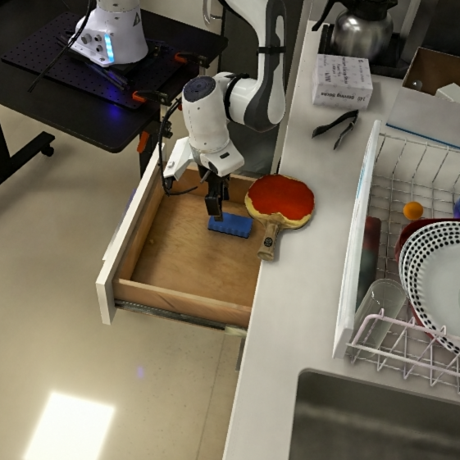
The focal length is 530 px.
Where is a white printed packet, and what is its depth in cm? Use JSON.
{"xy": [332, 85], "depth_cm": 137.5}
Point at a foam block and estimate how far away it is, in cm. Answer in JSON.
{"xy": [234, 228], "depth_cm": 131.0}
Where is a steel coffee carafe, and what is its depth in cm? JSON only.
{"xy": [360, 32], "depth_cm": 147.2}
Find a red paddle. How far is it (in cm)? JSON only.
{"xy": [273, 212], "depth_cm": 113.9}
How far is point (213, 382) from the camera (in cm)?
180.2
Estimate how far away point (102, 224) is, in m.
2.246
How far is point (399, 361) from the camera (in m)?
0.935
